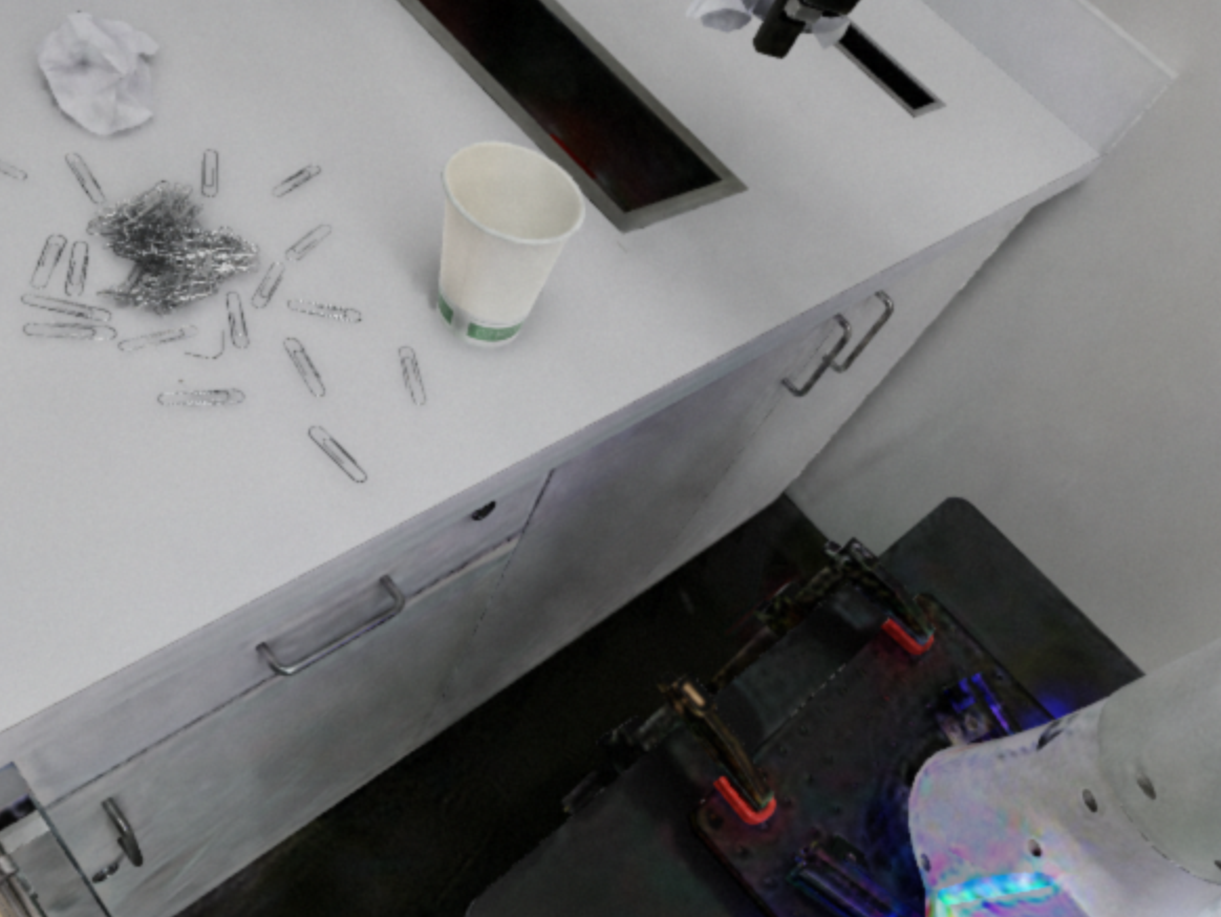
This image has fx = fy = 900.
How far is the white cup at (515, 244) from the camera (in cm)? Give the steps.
Actual size: about 7.6 cm
Edges: (443, 243), (564, 246)
Size in pixels = sqrt((564 - 443)^2 + (246 - 243)^2) = 121 px
Distance = focal length * actual size / size in pixels = 900 * 7.6 / 121 = 56.5 cm
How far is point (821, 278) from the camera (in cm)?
78.4
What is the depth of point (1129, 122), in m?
1.04
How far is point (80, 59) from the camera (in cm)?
60.4
